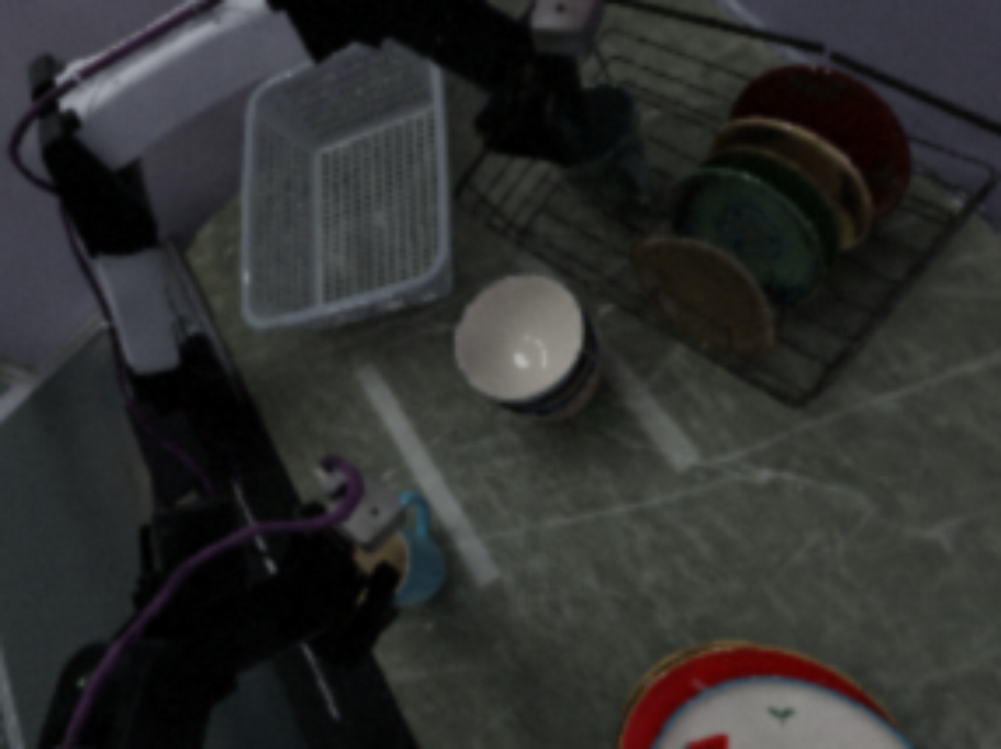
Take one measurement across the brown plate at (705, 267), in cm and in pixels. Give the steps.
Actual size: about 14.3 cm
Opposite edges: (630, 256), (773, 327)
Size in pixels = sqrt((773 - 630)^2 + (327 - 256)^2) = 160 px
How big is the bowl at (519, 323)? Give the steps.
Actual size: about 12.0 cm
Opposite edges: (455, 339), (583, 339)
Size in pixels = 583 - 455 = 128 px
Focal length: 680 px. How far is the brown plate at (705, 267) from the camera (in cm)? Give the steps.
Depth = focal length * actual size / size in pixels = 680 * 14.3 / 160 = 60.8 cm
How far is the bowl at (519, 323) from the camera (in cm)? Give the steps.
Depth = focal length * actual size / size in pixels = 680 * 12.0 / 128 = 63.8 cm
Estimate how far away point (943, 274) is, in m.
0.60
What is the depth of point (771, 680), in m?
0.52
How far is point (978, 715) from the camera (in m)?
0.53
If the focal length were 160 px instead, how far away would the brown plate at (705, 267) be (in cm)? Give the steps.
Depth = focal length * actual size / size in pixels = 160 * 14.3 / 160 = 14.3 cm
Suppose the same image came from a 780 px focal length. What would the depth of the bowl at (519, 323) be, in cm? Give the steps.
Depth = focal length * actual size / size in pixels = 780 * 12.0 / 128 = 73.1 cm
